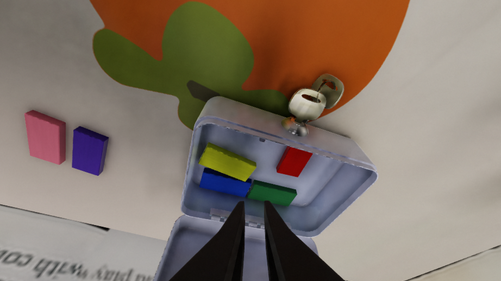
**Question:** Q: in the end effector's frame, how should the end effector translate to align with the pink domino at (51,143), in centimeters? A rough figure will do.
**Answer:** left 16 centimetres / up 2 centimetres

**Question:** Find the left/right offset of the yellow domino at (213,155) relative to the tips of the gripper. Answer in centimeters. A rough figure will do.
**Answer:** left 3 centimetres

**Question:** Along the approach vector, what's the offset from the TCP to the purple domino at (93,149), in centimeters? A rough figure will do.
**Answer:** 5 centimetres

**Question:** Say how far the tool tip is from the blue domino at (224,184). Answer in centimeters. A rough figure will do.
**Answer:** 6 centimetres

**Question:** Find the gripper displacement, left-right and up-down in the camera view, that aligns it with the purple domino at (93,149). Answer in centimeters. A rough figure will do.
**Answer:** left 13 centimetres / up 2 centimetres

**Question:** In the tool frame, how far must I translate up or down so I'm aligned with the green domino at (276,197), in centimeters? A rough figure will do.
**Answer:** down 4 centimetres

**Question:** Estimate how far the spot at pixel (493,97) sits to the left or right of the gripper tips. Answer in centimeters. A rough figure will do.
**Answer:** right 18 centimetres

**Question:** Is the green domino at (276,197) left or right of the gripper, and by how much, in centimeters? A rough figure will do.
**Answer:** right 2 centimetres

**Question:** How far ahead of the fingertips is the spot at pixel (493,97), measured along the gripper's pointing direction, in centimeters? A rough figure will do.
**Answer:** 5 centimetres

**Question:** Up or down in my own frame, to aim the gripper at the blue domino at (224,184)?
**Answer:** down

